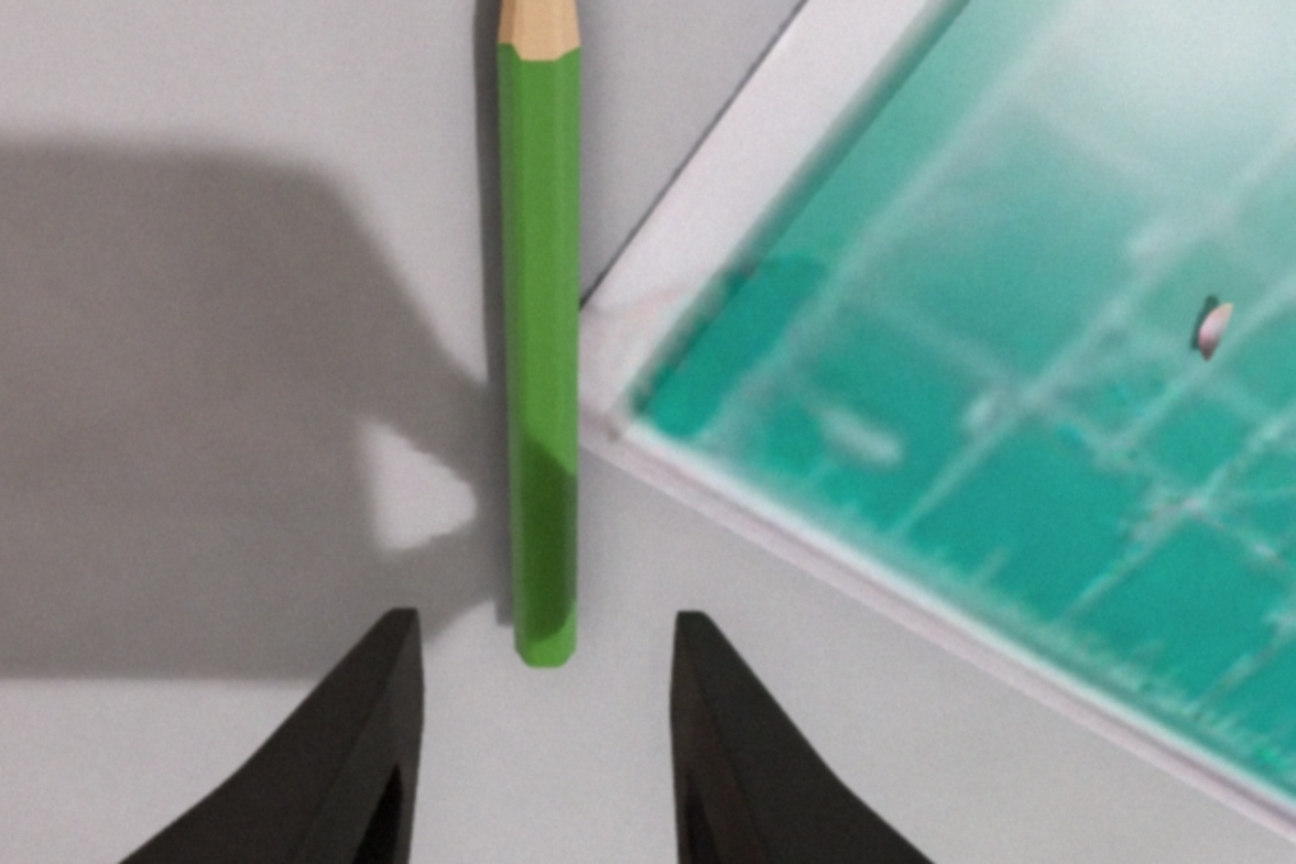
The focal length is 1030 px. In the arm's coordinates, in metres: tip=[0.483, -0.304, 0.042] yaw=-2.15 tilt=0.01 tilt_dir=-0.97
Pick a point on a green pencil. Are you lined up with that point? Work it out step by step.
Green pencil: pixel (535, 325)
Where the gripper would land: (550, 570)
Offset right in the image ≈ -0.001 m
Offset up in the image ≈ 0.033 m
Image right, in the arm's axes = (cos(yaw), sin(yaw)) = (cos(-2.15), sin(-2.15)) = (-0.547, -0.837)
Image up, in the arm's axes = (-sin(yaw), cos(yaw)) = (0.837, -0.547)
Move = offset right × image right + offset up × image up = -0.001 × (-0.547, -0.837) + 0.033 × (0.837, -0.547) = (0.028, -0.017) m
Goal = tip + move = (0.483, -0.304) + (0.028, -0.017) = (0.511, -0.321) m
Distance to move = √(0.028² + (-0.017)²) = 0.033 m
Lined up (within 0.02 m)? 0.033 ≥ 0.02, so no
